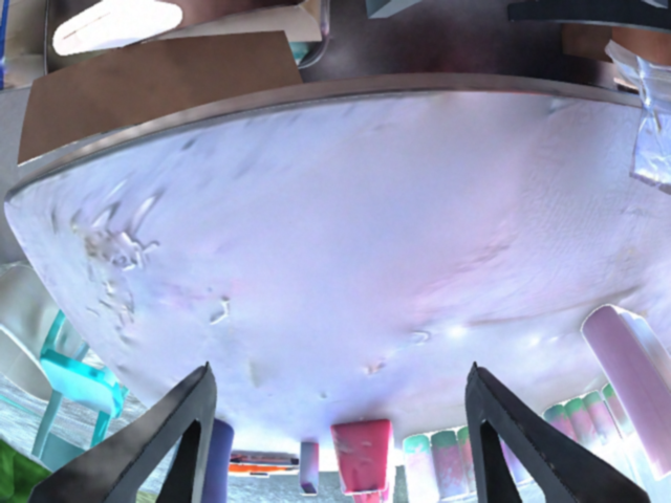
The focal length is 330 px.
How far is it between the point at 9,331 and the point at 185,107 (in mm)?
1402

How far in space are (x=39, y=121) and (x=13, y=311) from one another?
4.103 feet

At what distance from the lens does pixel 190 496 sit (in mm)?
79

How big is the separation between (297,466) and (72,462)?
51.4 cm

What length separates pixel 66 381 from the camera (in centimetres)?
98.5

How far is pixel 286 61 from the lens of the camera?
305mm

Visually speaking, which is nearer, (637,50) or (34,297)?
(637,50)

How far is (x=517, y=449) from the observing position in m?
0.07

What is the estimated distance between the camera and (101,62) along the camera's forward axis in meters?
0.30

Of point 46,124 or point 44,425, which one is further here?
point 44,425

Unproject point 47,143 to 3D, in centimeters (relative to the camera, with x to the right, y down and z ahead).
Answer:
(-37.1, -14.0, 29.7)

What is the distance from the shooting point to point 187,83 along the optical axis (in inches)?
11.80

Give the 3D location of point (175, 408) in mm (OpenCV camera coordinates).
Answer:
(-46, 45, 80)

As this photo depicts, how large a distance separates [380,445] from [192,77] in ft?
1.55

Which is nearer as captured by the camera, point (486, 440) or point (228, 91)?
point (486, 440)

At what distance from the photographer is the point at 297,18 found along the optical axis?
34.2 cm

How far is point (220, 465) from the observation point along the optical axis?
334mm
